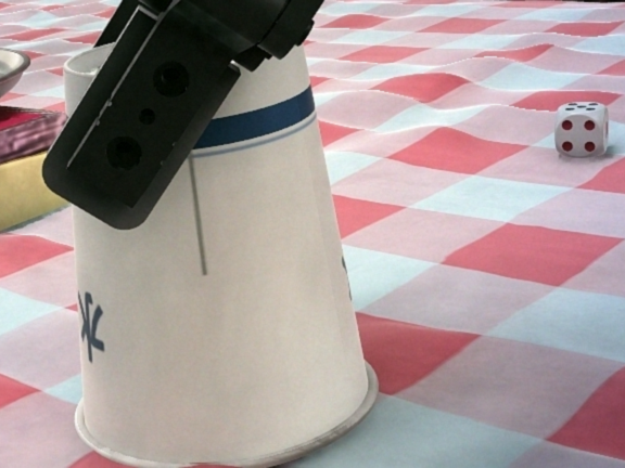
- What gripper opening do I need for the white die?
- about 20 millimeters
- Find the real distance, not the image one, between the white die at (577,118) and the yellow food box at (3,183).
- about 211 millimeters
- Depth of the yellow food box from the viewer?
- about 457 millimeters
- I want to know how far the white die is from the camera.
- about 456 millimeters
